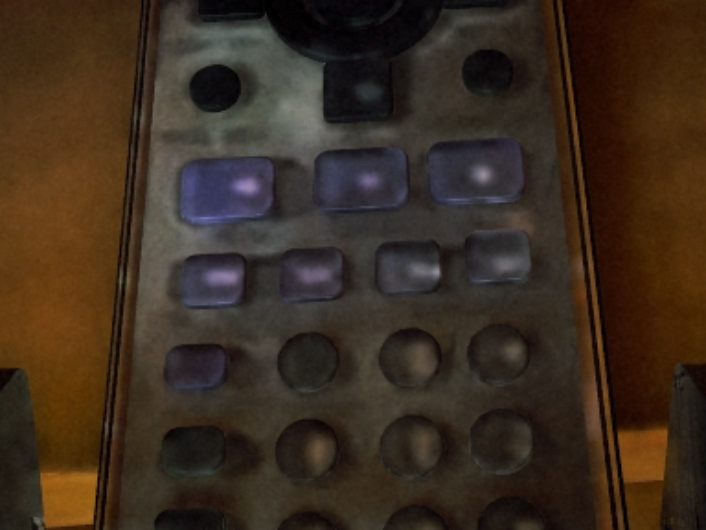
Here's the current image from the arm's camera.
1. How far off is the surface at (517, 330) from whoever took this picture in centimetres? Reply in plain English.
Estimated at 10.9cm.
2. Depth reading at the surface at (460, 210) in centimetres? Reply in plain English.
Depth: 11.7cm.
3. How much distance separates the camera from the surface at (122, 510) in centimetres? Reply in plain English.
The camera is 10.5cm from the surface at (122, 510).
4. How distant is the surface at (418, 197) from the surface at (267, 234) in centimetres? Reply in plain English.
Just about 1.7cm.
